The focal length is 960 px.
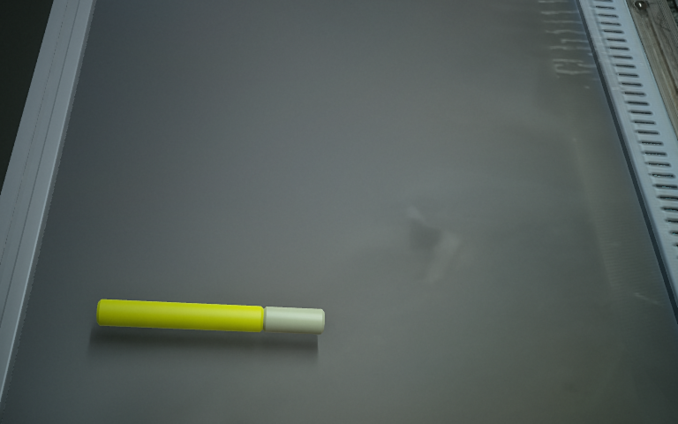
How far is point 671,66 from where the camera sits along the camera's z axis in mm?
786

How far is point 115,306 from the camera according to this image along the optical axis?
1.771ft

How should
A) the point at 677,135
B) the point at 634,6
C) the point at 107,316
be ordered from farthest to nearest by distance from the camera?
the point at 634,6, the point at 677,135, the point at 107,316

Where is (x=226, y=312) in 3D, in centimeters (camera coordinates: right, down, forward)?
(-6.4, 5.7, 54.6)

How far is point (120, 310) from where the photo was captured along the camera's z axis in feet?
1.768

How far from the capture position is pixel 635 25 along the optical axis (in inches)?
32.24

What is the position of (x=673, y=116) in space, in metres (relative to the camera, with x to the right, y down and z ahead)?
(0.258, -0.074, 0.745)

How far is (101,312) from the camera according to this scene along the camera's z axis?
53.8 centimetres

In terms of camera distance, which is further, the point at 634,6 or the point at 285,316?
the point at 634,6

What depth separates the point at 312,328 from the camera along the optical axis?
55.1 cm

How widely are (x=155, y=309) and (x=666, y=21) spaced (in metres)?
0.526

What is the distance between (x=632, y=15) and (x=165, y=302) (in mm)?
500

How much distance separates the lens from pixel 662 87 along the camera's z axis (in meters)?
0.768

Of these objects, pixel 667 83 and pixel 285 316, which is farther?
pixel 667 83

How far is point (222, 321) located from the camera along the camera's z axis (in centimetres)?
54.5
